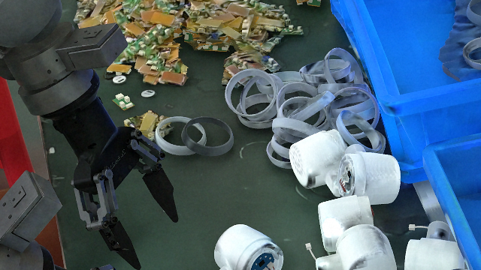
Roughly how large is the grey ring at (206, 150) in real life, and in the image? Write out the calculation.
True size ≈ 6.1 cm
Edge pixels: (181, 136), (232, 136)
Size in the image = 232 - 181 = 51 px
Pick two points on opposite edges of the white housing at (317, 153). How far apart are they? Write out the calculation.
True size ≈ 6.6 cm
Edge pixels: (312, 188), (321, 131)
Size in the image = √((321 - 312)² + (188 - 131)²) = 58 px
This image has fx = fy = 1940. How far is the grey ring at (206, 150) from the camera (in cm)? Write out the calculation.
Distance from the camera = focal length × true size / size in the image = 1940 × 6.1 / 51 = 232.0 cm
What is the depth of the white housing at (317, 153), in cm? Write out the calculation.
Distance from the camera = focal length × true size / size in the image = 1940 × 6.6 / 58 = 220.8 cm
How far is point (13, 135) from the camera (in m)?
3.175
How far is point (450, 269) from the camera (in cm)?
200.8
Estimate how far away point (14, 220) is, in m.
1.572
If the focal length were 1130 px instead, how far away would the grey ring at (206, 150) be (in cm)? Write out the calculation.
Distance from the camera = focal length × true size / size in the image = 1130 × 6.1 / 51 = 135.2 cm
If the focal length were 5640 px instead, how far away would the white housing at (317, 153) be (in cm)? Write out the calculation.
Distance from the camera = focal length × true size / size in the image = 5640 × 6.6 / 58 = 641.8 cm
